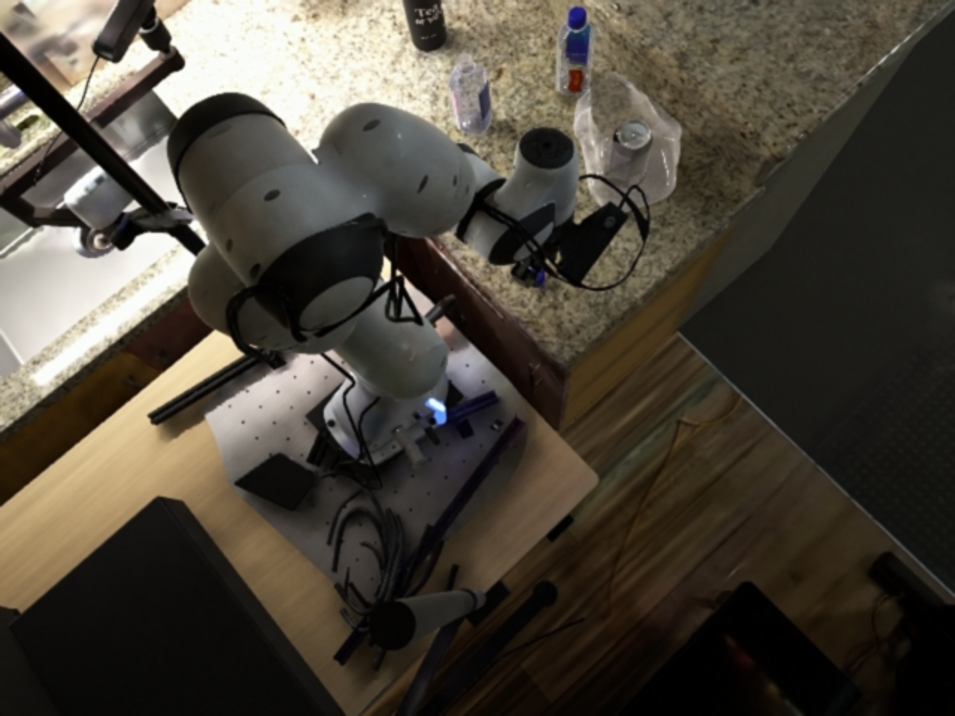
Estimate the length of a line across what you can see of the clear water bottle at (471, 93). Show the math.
True size ≈ 6.8 cm
Edges: (450, 97), (489, 91)
Size in pixels = √((489 - 450)² + (97 - 91)²) = 39 px
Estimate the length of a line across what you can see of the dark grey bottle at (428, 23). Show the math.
True size ≈ 6.8 cm
Edges: (409, 27), (444, 20)
Size in pixels = √((444 - 409)² + (27 - 20)²) = 36 px
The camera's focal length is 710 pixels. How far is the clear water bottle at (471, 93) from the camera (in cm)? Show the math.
Distance from the camera = focal length × true size / size in pixels = 710 × 6.8 / 39 = 123.8 cm
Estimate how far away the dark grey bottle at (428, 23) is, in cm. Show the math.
Distance from the camera = focal length × true size / size in pixels = 710 × 6.8 / 36 = 134.1 cm
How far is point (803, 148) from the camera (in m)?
1.358
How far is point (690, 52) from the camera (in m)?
1.215
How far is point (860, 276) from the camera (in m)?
2.146
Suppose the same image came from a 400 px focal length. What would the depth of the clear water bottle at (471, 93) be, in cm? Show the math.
Distance from the camera = focal length × true size / size in pixels = 400 × 6.8 / 39 = 69.7 cm
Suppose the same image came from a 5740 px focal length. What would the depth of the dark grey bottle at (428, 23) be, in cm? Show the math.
Distance from the camera = focal length × true size / size in pixels = 5740 × 6.8 / 36 = 1084.2 cm
